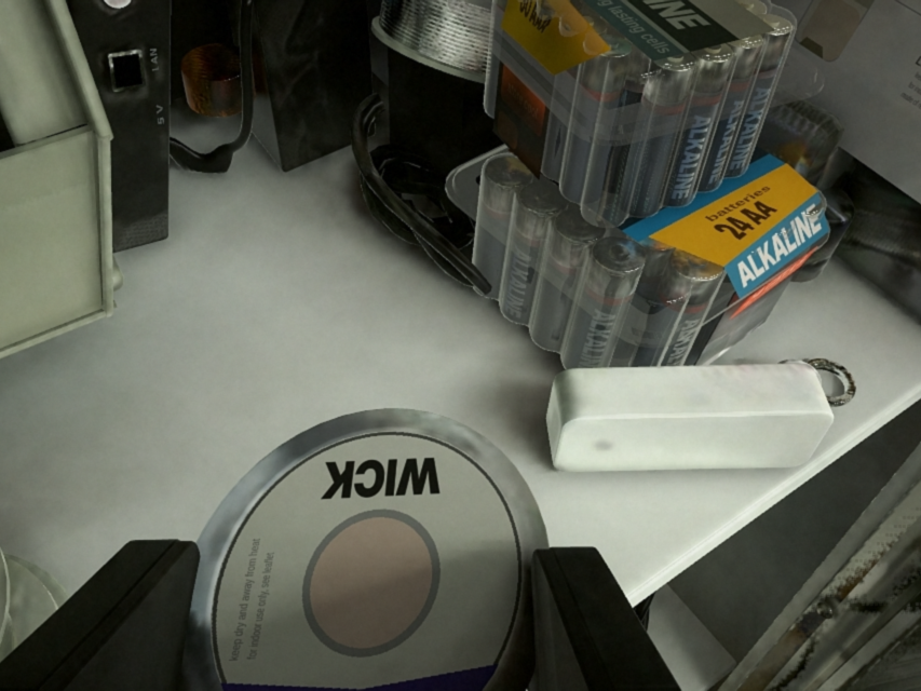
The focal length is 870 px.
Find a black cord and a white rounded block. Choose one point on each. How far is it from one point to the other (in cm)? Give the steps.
Black cord: at (390, 158), depth ≈ 29.7 cm
White rounded block: at (667, 430), depth ≈ 22.3 cm
Gap across the image ≈ 11.3 cm
Depth gap = 29.7 - 22.3 = 7.4 cm
Straight-line distance = √(gap across the image² + depth gap²) = √(11.3² + 7.4²) = 13.5 cm
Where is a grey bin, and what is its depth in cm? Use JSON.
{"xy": [22, 208], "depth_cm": 19.2}
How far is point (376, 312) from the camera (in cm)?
27.5
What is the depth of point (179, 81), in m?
0.338
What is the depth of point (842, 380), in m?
0.259
